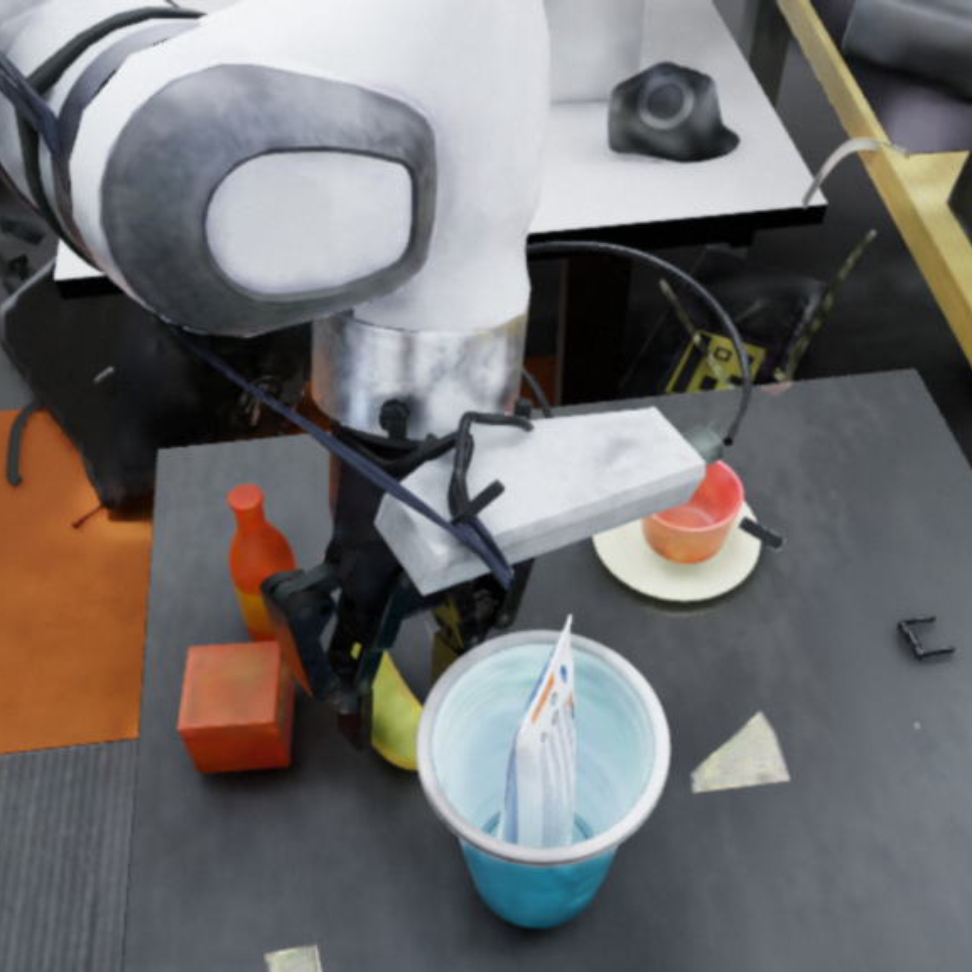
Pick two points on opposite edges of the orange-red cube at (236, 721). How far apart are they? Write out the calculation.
Real size ≈ 6.2 cm
Endpoints: (231, 644), (240, 769)
Size in pixels = √((240 - 231)² + (769 - 644)²) = 125 px
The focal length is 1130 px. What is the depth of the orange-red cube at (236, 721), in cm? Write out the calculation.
Distance = focal length × real size / size in pixels = 1130 × 6.2 / 125 = 56.0 cm
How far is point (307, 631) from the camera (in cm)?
48.3
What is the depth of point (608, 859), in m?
0.473
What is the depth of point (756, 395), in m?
0.739
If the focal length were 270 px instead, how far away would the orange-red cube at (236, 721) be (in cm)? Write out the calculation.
Distance = focal length × real size / size in pixels = 270 × 6.2 / 125 = 13.4 cm
